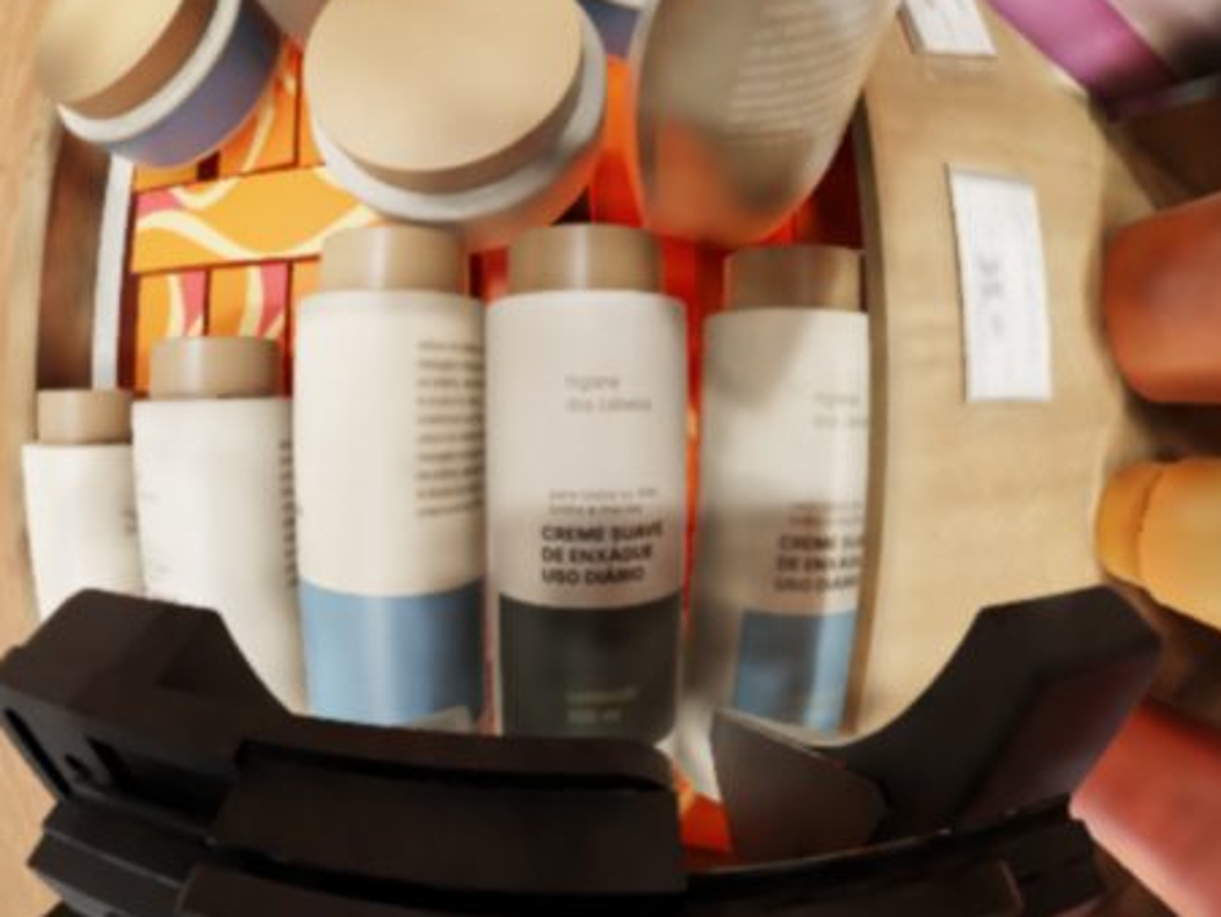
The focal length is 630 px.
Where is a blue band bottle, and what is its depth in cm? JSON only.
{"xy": [408, 405], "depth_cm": 15.9}
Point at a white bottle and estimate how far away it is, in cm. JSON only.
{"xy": [595, 527], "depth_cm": 15.3}
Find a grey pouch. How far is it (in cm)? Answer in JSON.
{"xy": [747, 120], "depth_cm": 11.1}
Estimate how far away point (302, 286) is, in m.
0.217
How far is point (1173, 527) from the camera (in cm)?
9.8
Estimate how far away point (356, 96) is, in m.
0.146
